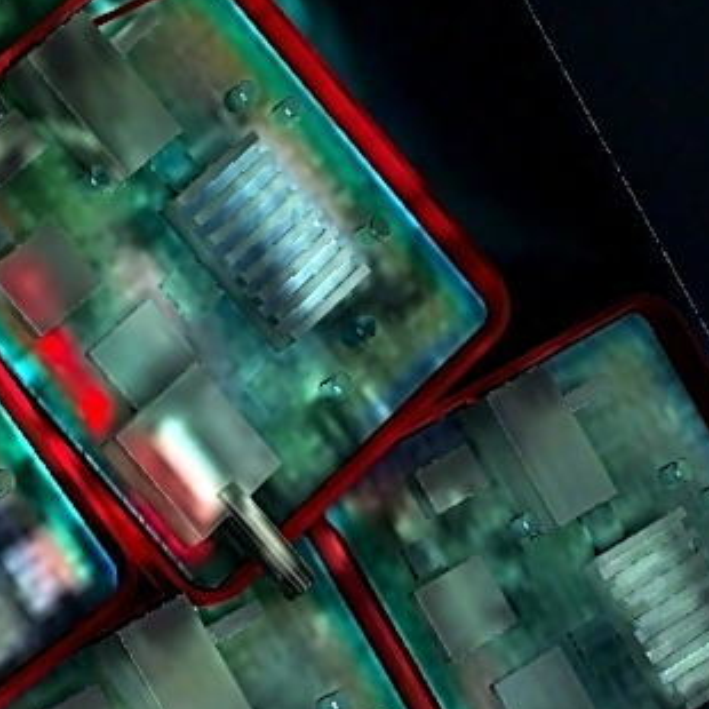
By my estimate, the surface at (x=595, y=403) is 101 cm from the camera.
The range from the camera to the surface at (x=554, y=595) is 98 cm.
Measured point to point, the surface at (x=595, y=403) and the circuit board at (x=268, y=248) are 10 cm apart.
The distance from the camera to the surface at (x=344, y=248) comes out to 96 cm.
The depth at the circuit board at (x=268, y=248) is 96 cm.
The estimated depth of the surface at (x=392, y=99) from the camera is 108 cm.
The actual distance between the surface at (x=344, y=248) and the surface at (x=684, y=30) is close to 69 cm.
